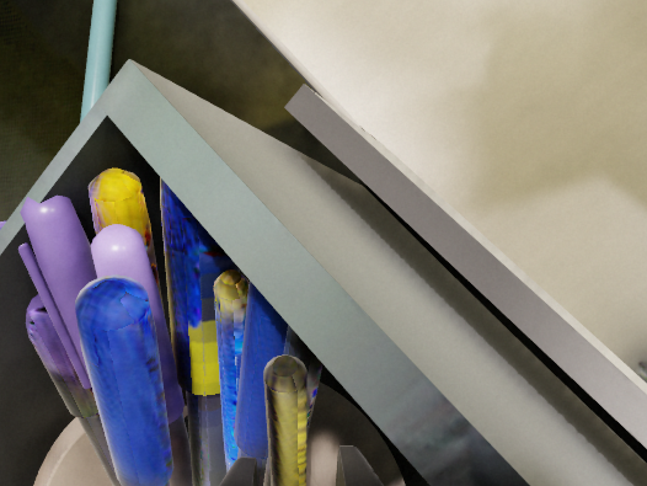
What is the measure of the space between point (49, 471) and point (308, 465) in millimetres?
68

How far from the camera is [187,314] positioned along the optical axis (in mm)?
111

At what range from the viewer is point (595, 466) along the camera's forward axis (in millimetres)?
107

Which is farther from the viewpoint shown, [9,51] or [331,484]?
[9,51]

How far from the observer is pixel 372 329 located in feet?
0.255

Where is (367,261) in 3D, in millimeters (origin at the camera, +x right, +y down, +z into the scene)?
(7, 3, 106)

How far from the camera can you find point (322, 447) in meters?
0.148

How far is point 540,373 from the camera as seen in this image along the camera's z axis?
15.1 cm

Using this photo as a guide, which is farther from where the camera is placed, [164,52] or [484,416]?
[164,52]

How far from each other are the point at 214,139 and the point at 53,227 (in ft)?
0.095

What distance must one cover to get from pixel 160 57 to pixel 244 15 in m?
0.032

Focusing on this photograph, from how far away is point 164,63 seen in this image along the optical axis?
0.731 ft

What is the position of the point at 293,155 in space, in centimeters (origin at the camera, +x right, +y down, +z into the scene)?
(-0.6, -1.8, 13.9)

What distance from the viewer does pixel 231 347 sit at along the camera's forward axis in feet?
0.354

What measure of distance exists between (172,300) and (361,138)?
0.151 ft

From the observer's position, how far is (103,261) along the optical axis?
9.7 centimetres
